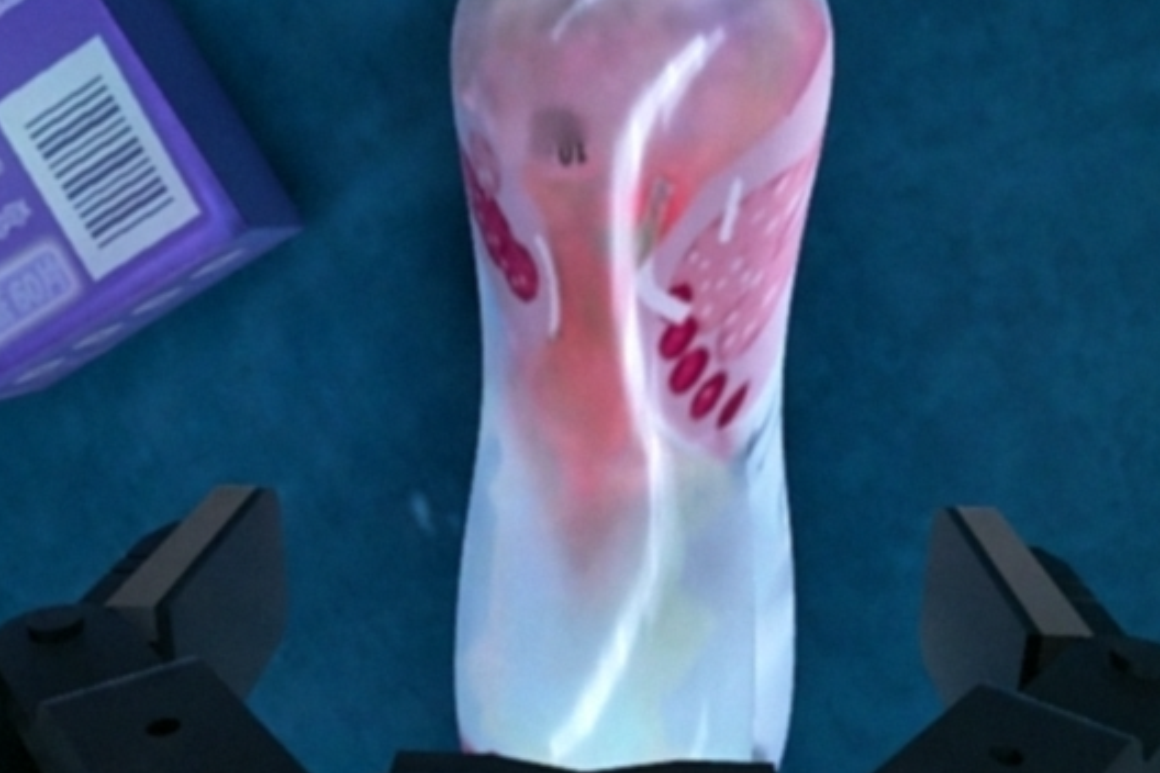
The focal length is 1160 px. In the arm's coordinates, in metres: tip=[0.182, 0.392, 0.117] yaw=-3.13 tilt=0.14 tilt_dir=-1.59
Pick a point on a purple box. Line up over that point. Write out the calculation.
Purple box: pixel (58, 198)
Spot straight below the gripper: (608, 479)
Offset right in the picture: about -0.099 m
Offset up in the picture: about 0.045 m
Picture right, in the arm's axes = (cos(yaw), sin(yaw)) = (cos(-3.13), sin(-3.13)) = (-1.000, -0.012)
Picture up, in the arm's axes = (-sin(yaw), cos(yaw)) = (0.012, -1.000)
Move = offset right * picture right + offset up * picture up = -0.099 * (-1.000, -0.012) + 0.045 * (0.012, -1.000) = (0.100, -0.044) m
New position = tip + move = (0.182, 0.392) + (0.100, -0.044) = (0.282, 0.348) m
Distance to move = sqrt(0.100^2 + (-0.044)^2) = 0.109 m
Lined up before the move (within 0.02 m)? 0.109 >= 0.02, so no
